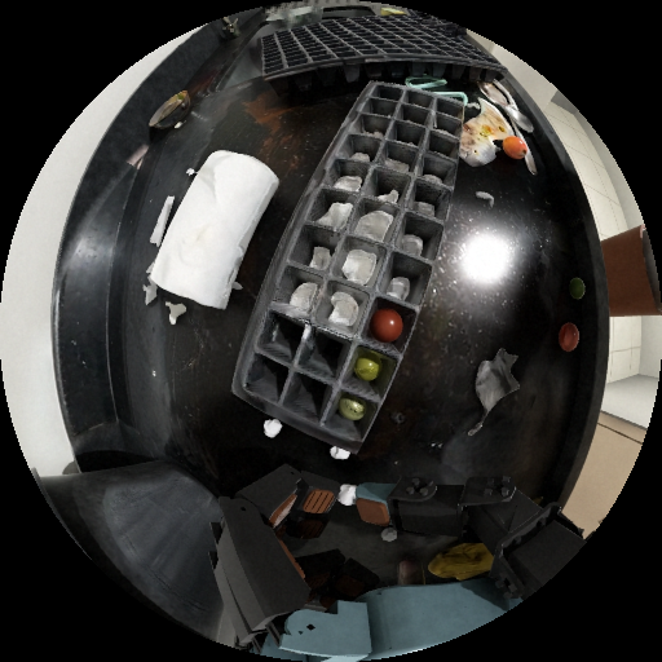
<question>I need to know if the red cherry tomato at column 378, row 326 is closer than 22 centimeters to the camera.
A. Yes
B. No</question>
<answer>A. Yes</answer>
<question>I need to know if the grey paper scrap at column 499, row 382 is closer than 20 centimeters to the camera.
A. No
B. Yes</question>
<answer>B. Yes</answer>
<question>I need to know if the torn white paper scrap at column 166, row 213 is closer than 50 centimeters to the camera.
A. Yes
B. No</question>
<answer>A. Yes</answer>
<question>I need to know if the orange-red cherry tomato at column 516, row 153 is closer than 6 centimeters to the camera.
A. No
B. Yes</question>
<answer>A. No</answer>
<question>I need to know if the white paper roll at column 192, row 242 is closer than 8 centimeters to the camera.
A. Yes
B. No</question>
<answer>B. No</answer>
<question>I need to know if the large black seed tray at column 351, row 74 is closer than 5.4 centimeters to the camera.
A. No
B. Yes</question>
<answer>A. No</answer>
